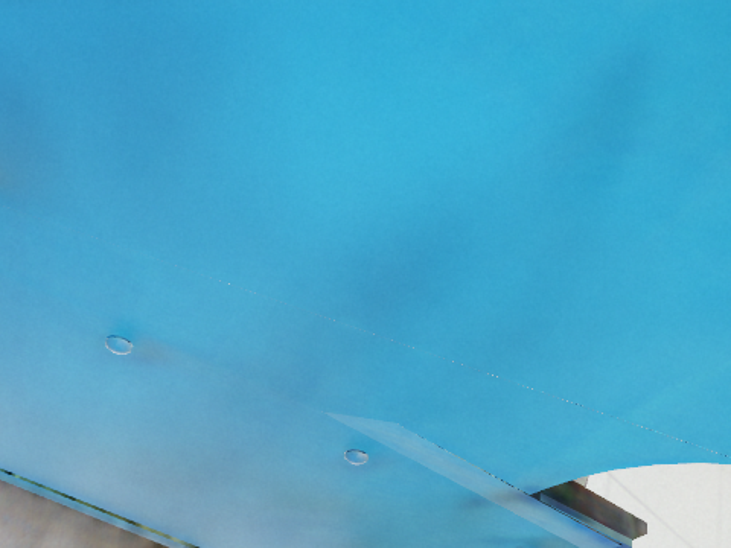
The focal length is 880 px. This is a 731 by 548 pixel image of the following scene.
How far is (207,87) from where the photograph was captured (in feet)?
0.504

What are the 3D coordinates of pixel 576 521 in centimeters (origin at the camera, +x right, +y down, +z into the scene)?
(6.6, 7.7, 27.0)

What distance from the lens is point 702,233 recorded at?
6.33 inches

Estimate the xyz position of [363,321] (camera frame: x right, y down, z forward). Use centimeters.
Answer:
(0.0, 1.1, 20.3)

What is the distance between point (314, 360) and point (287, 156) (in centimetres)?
7.1

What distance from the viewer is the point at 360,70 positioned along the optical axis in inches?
5.69

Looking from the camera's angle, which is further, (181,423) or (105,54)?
(181,423)

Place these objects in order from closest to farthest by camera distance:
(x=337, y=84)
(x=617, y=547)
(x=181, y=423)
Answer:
1. (x=337, y=84)
2. (x=181, y=423)
3. (x=617, y=547)

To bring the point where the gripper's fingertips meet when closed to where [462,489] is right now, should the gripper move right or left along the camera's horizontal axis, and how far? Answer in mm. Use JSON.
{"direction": "right", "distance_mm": 29}

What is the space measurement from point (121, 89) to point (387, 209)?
53 millimetres

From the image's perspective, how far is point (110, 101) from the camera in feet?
0.526

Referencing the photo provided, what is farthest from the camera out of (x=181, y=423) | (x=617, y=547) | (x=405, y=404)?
(x=617, y=547)

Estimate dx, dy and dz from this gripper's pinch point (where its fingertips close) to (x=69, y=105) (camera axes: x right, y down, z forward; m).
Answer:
(-0.055, -0.014, 0.078)

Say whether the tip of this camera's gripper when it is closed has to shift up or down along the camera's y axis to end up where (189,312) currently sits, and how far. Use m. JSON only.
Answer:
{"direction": "down", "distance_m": 0.026}

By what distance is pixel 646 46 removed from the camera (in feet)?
0.430

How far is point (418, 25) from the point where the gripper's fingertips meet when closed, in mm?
55

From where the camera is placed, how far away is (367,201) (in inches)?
6.68

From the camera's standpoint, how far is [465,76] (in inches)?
5.58

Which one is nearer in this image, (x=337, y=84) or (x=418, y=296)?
(x=337, y=84)

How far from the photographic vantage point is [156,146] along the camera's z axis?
16.8 centimetres

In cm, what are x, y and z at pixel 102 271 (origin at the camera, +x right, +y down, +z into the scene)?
(-6.0, -0.1, 20.5)

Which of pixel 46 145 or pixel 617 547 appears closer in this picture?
pixel 46 145

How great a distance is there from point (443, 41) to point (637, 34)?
29 millimetres

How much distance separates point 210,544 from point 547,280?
216 millimetres

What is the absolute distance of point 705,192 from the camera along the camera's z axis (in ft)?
0.500

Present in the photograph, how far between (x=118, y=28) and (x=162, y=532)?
242mm
